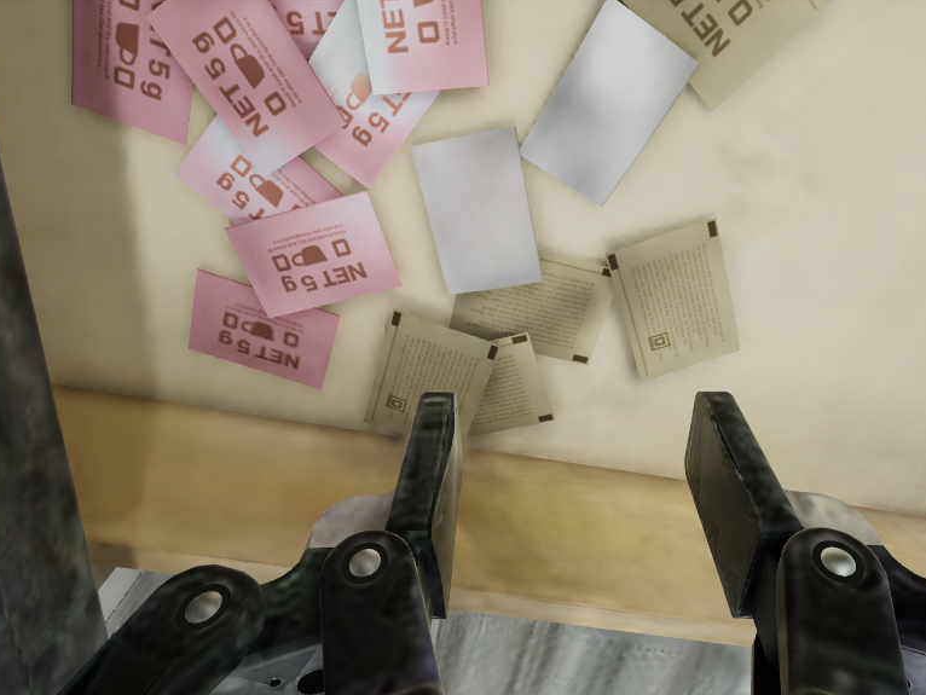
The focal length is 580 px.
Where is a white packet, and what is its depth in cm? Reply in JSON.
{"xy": [485, 183], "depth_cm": 21.2}
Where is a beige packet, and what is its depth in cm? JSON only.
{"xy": [683, 299], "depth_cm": 23.5}
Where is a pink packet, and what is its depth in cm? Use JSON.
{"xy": [256, 61], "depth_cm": 19.1}
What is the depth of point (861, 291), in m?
0.239
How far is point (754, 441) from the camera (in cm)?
10.1
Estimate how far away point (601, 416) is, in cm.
26.8
